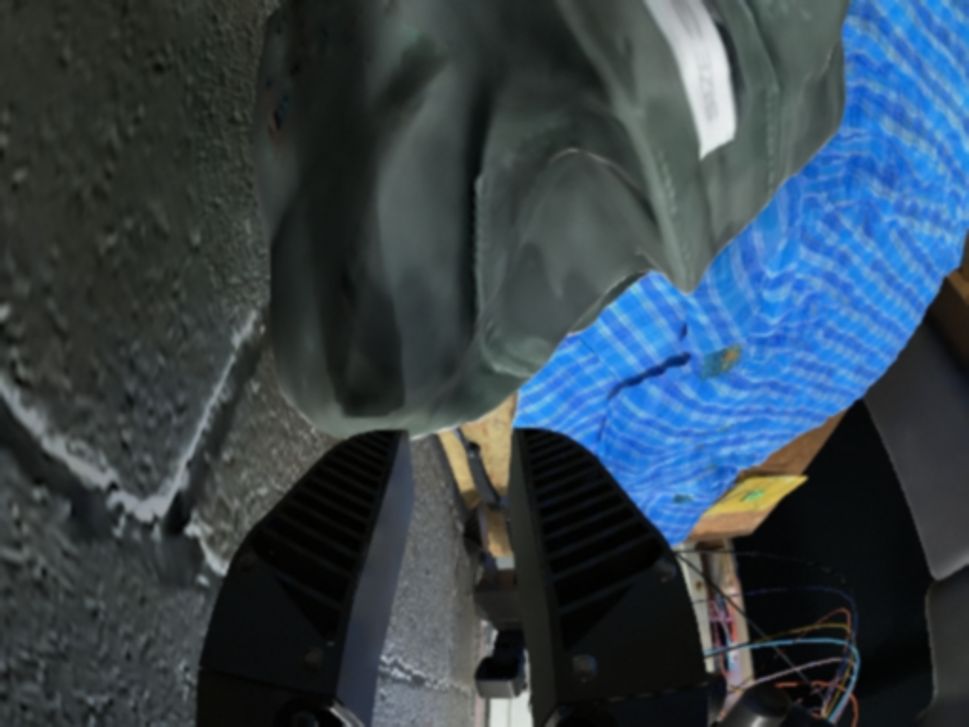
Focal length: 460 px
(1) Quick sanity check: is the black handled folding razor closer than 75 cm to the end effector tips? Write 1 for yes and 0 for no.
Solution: 1
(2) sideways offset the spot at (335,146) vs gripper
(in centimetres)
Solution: 2.8 to the left
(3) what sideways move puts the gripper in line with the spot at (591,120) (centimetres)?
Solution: 3.0 to the right
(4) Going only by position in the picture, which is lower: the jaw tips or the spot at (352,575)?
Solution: the spot at (352,575)
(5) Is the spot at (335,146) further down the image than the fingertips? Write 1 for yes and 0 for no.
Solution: 0
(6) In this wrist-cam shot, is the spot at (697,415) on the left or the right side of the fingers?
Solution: right
